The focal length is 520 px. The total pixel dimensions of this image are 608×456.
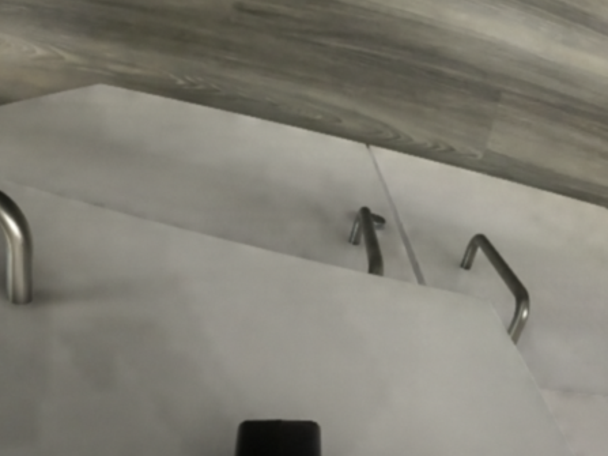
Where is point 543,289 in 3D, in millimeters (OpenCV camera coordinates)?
(173, 47, 349)

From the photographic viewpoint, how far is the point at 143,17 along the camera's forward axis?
0.78 metres

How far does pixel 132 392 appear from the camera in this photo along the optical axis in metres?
0.11

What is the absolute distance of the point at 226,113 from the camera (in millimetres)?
710

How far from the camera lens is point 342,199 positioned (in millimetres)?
445

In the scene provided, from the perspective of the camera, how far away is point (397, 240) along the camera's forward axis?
14.91 inches

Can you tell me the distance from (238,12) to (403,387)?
76.1 centimetres

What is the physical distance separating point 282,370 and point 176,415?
0.03 m

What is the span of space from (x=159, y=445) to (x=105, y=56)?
84.5 centimetres

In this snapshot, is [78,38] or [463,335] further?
[78,38]

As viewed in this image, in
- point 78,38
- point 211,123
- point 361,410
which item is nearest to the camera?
point 361,410

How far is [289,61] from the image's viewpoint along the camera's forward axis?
31.56 inches

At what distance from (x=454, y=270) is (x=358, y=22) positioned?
55.5 cm

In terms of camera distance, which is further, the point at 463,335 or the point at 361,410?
the point at 463,335

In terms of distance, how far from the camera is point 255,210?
0.37 m

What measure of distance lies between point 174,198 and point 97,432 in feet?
0.88

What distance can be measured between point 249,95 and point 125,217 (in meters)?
0.66

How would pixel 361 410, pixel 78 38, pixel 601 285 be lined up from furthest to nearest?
pixel 78 38 → pixel 601 285 → pixel 361 410

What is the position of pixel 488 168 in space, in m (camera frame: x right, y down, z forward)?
(0.316, -0.098, 0.846)

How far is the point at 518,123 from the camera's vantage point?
818 mm

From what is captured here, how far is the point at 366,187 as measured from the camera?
0.50 metres

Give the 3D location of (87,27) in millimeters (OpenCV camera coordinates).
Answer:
(-372, -337, 791)

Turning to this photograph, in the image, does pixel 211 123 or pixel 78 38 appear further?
pixel 78 38
